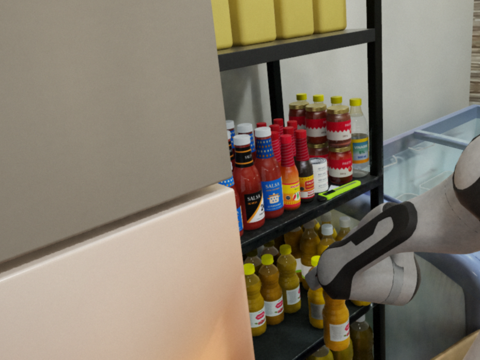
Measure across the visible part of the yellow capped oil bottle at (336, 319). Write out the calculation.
Real size ≈ 6.1 cm
Edges: (322, 320), (349, 319)
Size in the image = √((349 - 322)² + (320 - 319)²) = 27 px
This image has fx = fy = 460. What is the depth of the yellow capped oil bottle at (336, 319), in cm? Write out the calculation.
Depth = focal length · real size / size in the image = 460 · 6.1 / 27 = 103.9 cm
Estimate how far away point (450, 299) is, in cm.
120.9
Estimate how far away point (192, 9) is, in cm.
44.6
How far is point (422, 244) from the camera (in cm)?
66.6
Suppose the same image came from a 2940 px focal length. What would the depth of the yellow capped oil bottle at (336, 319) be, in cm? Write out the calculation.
Depth = focal length · real size / size in the image = 2940 · 6.1 / 27 = 664.2 cm
